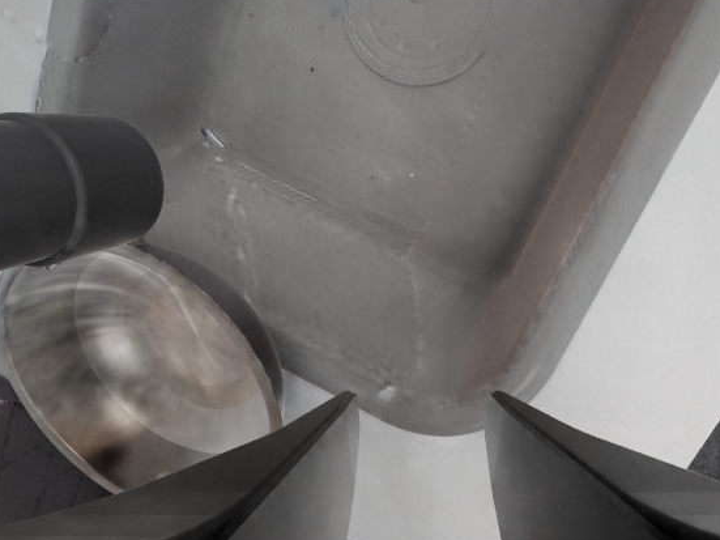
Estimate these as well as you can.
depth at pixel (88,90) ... 18.3cm.
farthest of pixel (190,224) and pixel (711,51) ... Pixel (190,224).
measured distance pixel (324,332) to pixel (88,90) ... 11.0cm.
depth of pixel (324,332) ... 18.0cm.
